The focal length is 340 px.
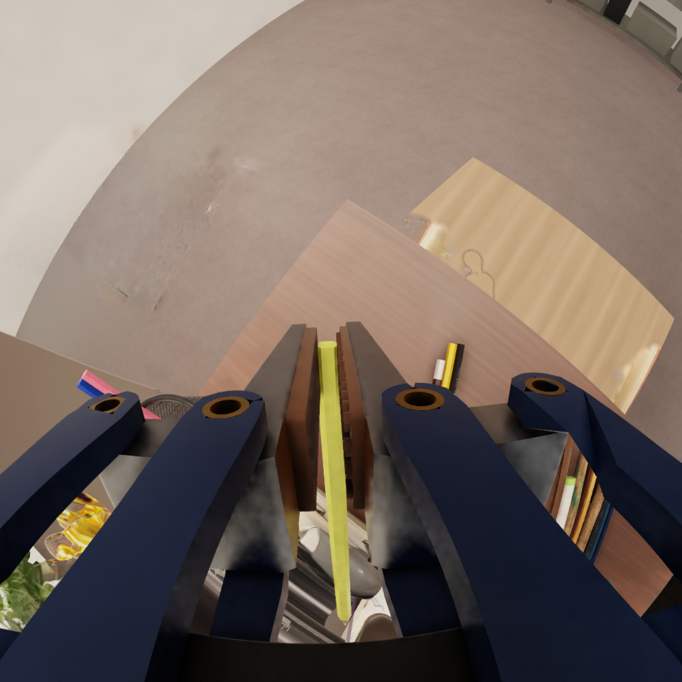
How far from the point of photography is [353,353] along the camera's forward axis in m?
0.073

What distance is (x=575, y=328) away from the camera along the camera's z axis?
514 millimetres

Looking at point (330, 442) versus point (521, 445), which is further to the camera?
point (330, 442)

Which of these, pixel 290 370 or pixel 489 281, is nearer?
pixel 290 370

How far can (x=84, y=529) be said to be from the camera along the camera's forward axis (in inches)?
5.98

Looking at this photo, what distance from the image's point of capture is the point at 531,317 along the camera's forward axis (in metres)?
0.525

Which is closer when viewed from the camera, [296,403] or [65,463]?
[65,463]

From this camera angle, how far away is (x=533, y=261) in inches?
21.17

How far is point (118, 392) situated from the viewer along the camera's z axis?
187 millimetres

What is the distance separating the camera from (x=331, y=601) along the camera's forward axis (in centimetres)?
23.3

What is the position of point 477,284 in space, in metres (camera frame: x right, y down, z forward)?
(0.229, -0.095, 0.541)

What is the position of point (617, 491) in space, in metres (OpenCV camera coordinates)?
(0.026, 0.014, 0.023)

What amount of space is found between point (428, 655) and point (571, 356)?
2.082ft

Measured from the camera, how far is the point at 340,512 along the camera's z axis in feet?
0.379

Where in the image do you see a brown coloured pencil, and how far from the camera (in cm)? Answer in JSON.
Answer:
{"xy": [565, 455], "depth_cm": 24.7}

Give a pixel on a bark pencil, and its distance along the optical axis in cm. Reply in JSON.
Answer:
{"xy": [589, 525], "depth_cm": 22.5}

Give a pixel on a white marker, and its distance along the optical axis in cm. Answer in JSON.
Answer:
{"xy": [571, 479], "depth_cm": 23.9}

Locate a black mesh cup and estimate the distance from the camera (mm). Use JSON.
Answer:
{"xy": [165, 397], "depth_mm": 203}

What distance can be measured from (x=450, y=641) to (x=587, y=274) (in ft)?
2.268

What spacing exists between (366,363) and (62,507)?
2.18 inches

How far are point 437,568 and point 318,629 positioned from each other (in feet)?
0.658
